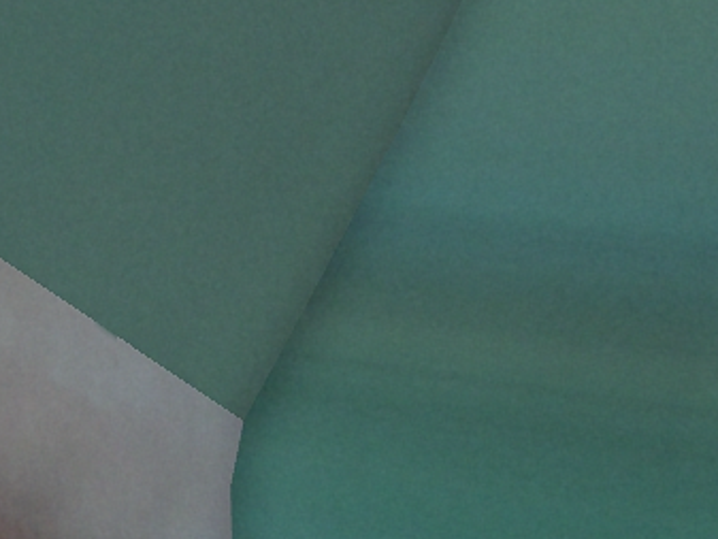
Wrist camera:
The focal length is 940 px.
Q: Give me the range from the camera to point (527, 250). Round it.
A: 15 centimeters
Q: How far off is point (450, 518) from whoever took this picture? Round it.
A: 14 centimeters
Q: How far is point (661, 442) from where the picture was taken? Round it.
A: 13 centimeters
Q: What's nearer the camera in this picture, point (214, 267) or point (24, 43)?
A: Point (24, 43)
